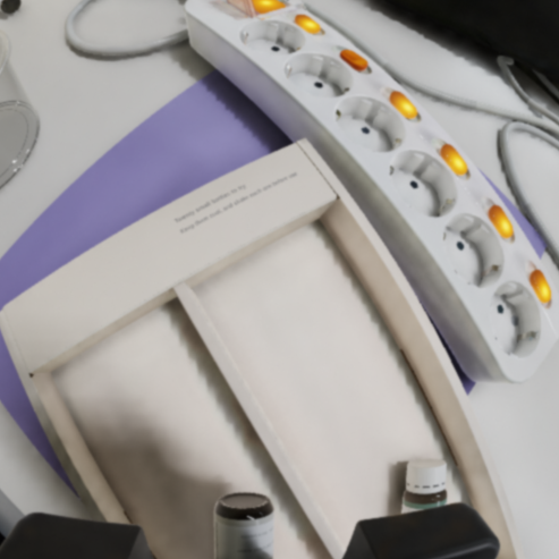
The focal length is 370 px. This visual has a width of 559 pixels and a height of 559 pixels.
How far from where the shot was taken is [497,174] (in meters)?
0.241

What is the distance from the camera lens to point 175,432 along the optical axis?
16.4 cm

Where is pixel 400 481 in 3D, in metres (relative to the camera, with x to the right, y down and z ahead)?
(0.070, 0.106, 0.172)

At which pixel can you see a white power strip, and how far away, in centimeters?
(268, 37), 21.5 centimeters

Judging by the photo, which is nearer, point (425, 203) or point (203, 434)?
point (203, 434)

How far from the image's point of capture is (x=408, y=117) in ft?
0.623

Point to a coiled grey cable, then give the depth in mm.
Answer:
[542,230], 226 mm

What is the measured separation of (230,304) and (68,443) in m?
0.106

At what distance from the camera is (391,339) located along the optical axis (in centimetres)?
19.2

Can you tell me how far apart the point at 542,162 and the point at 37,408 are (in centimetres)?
39.6

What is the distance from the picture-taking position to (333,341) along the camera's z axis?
18.7 cm

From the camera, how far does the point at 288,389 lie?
178mm

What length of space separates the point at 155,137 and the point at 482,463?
0.263 m

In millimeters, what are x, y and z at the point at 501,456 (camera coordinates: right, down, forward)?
(145, 103, 185)

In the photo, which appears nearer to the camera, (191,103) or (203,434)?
(203,434)

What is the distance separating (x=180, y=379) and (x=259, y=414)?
0.048m

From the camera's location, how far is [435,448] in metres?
0.179

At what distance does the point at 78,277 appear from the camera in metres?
0.151
